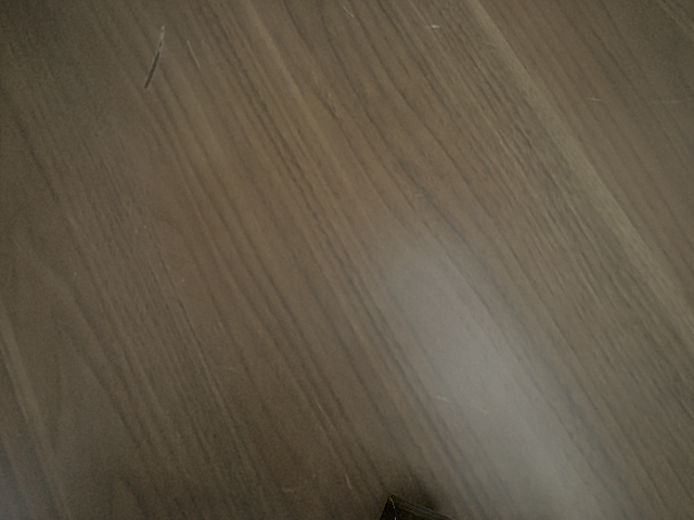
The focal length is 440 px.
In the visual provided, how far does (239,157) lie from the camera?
0.22m

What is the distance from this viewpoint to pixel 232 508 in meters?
0.19

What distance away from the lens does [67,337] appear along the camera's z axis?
0.672 ft

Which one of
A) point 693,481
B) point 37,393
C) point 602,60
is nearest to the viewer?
point 693,481

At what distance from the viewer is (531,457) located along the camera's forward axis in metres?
0.18

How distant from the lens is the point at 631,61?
0.720 feet

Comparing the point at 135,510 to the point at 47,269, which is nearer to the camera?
the point at 135,510

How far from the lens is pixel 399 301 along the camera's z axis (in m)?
0.20

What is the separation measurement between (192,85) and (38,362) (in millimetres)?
155

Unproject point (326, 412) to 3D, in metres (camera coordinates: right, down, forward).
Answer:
(-0.009, 0.067, 0.192)

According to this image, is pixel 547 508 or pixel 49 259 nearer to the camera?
pixel 547 508

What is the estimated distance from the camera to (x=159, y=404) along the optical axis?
19.7cm

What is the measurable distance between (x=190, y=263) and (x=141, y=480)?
97 mm

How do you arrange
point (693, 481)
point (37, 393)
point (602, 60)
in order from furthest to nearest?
point (602, 60), point (37, 393), point (693, 481)

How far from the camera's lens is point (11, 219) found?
0.22m

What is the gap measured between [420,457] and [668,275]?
13.8 centimetres

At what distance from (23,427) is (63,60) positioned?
188 millimetres

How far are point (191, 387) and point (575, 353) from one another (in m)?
0.17

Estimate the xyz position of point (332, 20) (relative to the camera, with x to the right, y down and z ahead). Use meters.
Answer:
(-0.008, -0.128, 0.233)

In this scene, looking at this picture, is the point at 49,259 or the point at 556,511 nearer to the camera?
the point at 556,511

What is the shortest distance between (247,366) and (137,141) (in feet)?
0.42

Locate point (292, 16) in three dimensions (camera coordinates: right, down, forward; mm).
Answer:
(-29, -131, 235)

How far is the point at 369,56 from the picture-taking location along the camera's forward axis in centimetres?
22.7
